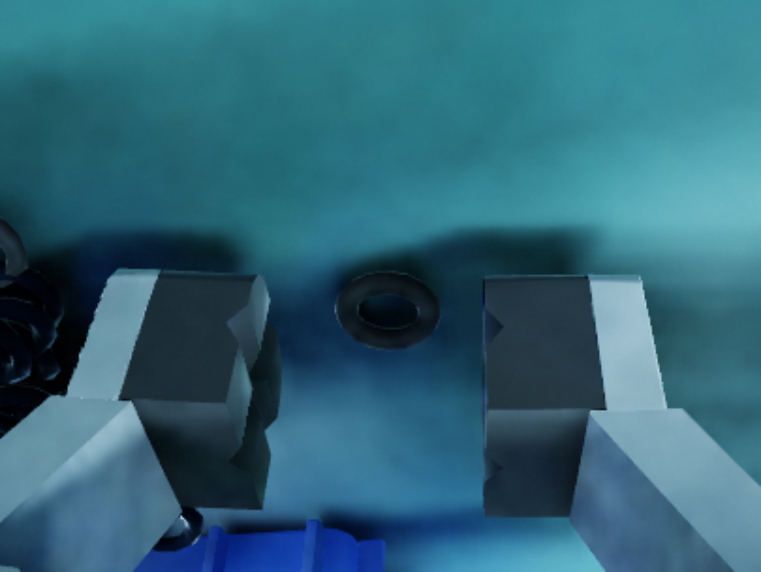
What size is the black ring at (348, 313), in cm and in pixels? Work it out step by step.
True span ≈ 1.1 cm
Edges: (334, 310), (441, 310)
Span in the image = 441 - 334 = 107 px
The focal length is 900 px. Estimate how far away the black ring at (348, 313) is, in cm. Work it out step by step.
Distance = focal length * true span / span in the image = 900 * 1.1 / 107 = 9.3 cm
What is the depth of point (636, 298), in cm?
7.8
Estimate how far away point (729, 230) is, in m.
0.091
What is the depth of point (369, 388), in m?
0.107
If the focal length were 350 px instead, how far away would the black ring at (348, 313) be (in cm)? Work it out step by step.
Distance = focal length * true span / span in the image = 350 * 1.1 / 107 = 3.6 cm
